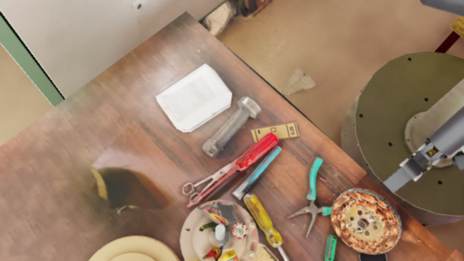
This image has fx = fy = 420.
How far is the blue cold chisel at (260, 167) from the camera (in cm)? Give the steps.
Physical size ≈ 14.1 cm
Edges: (236, 196), (279, 146)
Apparent size = √((279 − 236)² + (196 − 146)²) = 66 px
Distance from the camera = focal length × physical size ÷ apparent size = 420 × 14.1 ÷ 66 = 89.7 cm
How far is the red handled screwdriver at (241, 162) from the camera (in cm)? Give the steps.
Physical size ≈ 23.3 cm
Edges: (187, 208), (275, 135)
Apparent size = √((275 − 187)² + (208 − 135)²) = 114 px
Distance from the camera = focal length × physical size ÷ apparent size = 420 × 23.3 ÷ 114 = 85.8 cm
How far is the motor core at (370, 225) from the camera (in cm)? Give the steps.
Physical size ≈ 13.1 cm
Edges: (340, 195), (392, 247)
Apparent size = √((392 − 340)² + (247 − 195)²) = 74 px
Distance from the camera = focal length × physical size ÷ apparent size = 420 × 13.1 ÷ 74 = 74.4 cm
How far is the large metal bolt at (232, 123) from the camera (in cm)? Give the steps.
Physical size ≈ 14.9 cm
Edges: (205, 151), (255, 101)
Apparent size = √((255 − 205)² + (151 − 101)²) = 71 px
Distance from the camera = focal length × physical size ÷ apparent size = 420 × 14.9 ÷ 71 = 88.1 cm
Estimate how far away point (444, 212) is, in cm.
126.5
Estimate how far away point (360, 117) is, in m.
1.377
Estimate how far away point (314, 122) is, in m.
1.755
